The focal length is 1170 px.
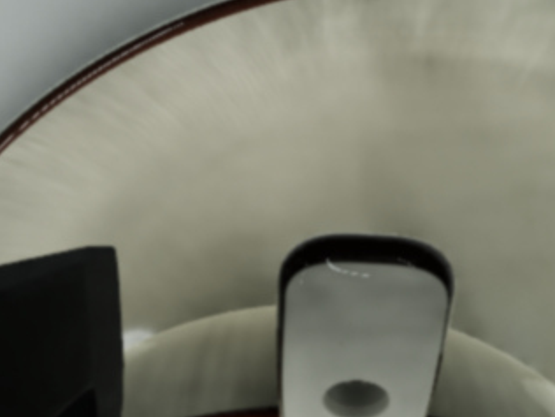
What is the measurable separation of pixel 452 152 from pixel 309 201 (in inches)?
0.93

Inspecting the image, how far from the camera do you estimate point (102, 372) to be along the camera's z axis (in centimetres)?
9.4

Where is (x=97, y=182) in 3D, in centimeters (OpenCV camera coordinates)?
(-2.7, -0.4, 17.9)

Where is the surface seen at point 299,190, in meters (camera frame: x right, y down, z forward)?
(0.003, -0.003, 0.186)

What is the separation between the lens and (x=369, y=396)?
0.119m

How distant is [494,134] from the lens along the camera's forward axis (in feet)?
0.596

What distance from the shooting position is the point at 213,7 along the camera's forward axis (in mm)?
154

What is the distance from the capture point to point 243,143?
0.181 meters

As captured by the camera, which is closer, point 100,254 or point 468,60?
point 100,254

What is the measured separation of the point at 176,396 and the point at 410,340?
0.125 feet

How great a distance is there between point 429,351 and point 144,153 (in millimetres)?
79

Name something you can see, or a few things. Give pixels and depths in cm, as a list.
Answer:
- white ceramic spoon [359, 326]: 10.7 cm

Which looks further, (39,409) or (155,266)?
(155,266)

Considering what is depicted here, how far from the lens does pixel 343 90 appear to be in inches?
6.93

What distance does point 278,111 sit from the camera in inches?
7.00

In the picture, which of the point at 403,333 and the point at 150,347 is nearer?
the point at 403,333

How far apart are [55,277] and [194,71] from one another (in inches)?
3.62

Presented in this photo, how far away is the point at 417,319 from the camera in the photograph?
0.107 m
